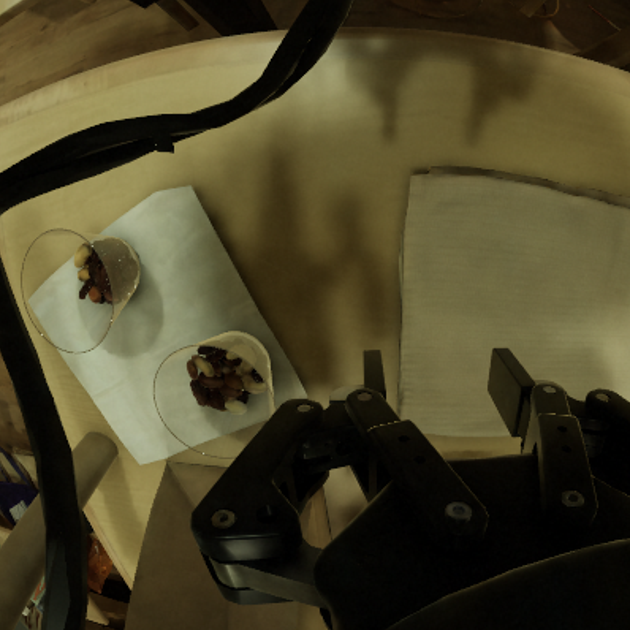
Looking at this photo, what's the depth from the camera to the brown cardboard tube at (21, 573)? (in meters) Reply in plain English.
The brown cardboard tube at (21, 573) appears at a camera distance of 0.209 meters.
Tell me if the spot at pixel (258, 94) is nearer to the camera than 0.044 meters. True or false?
false
